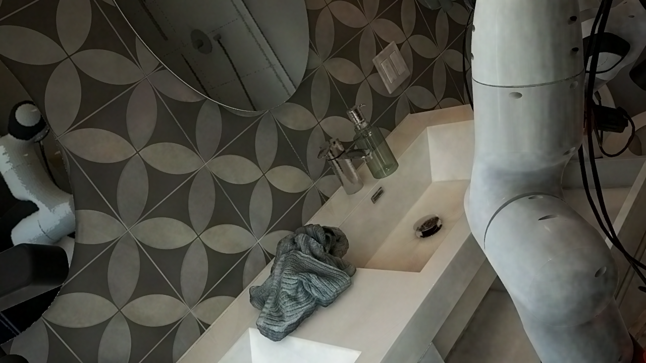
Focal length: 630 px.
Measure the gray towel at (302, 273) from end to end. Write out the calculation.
Physical size ≈ 24.5 cm
Opposite edges: (255, 308), (348, 241)
Size in the image = √((348 − 255)² + (308 − 241)²) = 115 px
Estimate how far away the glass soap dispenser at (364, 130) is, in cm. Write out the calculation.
Physical size ≈ 19.7 cm
Opposite edges: (351, 106), (388, 175)
Size in the image = √((388 − 351)² + (175 − 106)²) = 78 px
Depth = focal length × physical size ÷ size in the image = 630 × 19.7 ÷ 78 = 159.1 cm
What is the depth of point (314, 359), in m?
1.139
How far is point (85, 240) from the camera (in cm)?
120.3
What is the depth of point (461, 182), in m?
1.617
